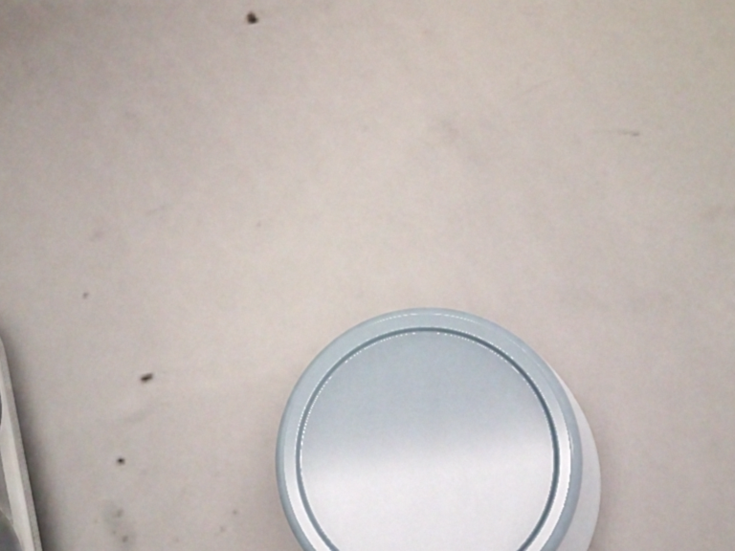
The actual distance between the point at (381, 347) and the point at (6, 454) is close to 4.6 in.
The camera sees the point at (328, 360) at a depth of 8.2 in.
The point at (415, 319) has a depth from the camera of 8.2 in.
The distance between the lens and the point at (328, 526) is 8.0 in.
